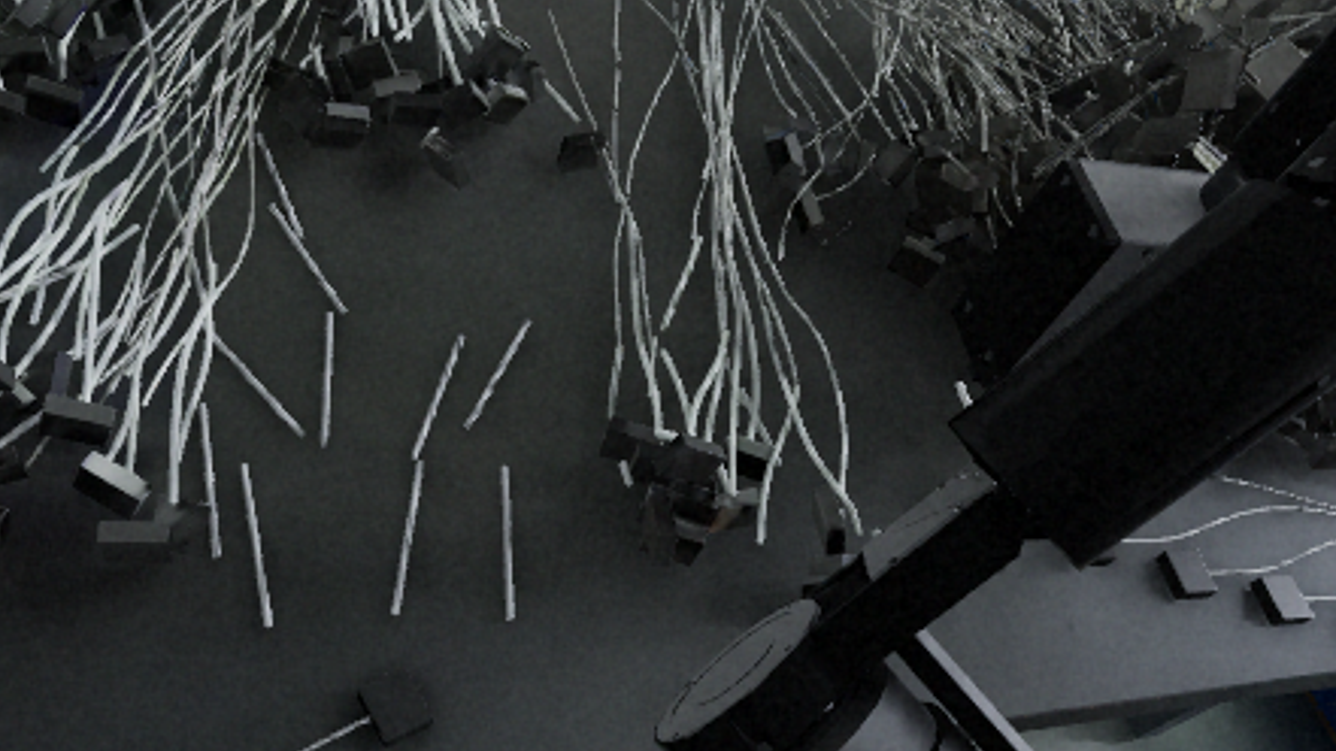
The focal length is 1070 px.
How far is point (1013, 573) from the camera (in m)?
0.627
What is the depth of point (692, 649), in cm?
55.2
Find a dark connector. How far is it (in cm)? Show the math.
Position in the image: (401, 713)
Edges: (378, 678), (409, 735)
Apparent span = sqrt((409 - 378)^2 + (735 - 678)^2) = 65 px
True span ≈ 3.1 cm
Depth = focal length * true span / apparent span = 1070 * 3.1 / 65 = 51.0 cm
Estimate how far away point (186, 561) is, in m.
0.515
